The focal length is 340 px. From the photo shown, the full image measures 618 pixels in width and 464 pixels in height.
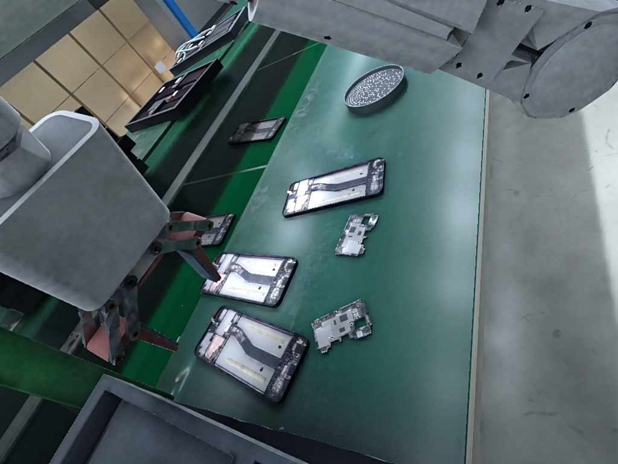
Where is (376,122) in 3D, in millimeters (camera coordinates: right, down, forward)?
(115, -186, 583)

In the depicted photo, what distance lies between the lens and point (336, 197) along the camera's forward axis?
0.51 metres

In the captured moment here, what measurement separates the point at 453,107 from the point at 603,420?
0.80 metres

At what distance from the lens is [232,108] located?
1030 millimetres

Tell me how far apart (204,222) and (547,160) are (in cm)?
136.9

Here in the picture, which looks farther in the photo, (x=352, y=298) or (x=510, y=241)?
(x=510, y=241)

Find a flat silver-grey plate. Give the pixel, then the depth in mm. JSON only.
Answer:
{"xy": [345, 318], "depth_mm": 380}

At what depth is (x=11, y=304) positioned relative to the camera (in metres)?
0.83

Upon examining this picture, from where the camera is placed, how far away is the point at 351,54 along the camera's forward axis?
0.80 m

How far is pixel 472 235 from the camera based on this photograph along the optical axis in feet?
1.20

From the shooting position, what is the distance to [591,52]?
0.18 m

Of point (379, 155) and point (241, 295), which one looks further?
point (379, 155)

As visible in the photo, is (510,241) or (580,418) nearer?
(580,418)

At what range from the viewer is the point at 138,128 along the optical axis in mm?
1388

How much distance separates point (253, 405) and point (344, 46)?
1.183 feet

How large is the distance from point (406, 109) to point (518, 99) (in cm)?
37.9

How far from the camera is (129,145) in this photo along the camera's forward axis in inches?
38.66

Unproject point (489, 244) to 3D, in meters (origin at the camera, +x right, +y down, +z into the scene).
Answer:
(0.611, 0.042, 1.160)

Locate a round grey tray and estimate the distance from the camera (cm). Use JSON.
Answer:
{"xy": [372, 88], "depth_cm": 63.3}
